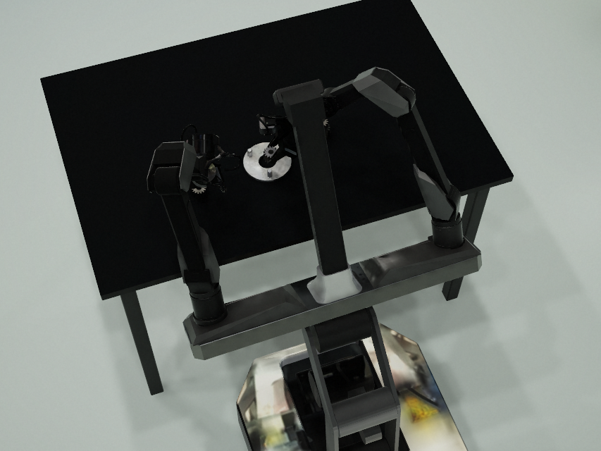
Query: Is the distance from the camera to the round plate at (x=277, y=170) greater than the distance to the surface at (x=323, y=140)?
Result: Yes.
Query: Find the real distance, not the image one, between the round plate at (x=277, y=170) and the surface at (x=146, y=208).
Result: 0.38 m.
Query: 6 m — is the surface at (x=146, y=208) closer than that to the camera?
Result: Yes.
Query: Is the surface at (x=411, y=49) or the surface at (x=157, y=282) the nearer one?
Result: The surface at (x=157, y=282).
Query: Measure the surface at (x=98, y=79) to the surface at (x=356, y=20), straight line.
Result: 0.83 m.
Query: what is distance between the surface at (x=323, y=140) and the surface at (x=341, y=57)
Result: 0.76 m.
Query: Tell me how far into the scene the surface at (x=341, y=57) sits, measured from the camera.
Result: 2.90 m.
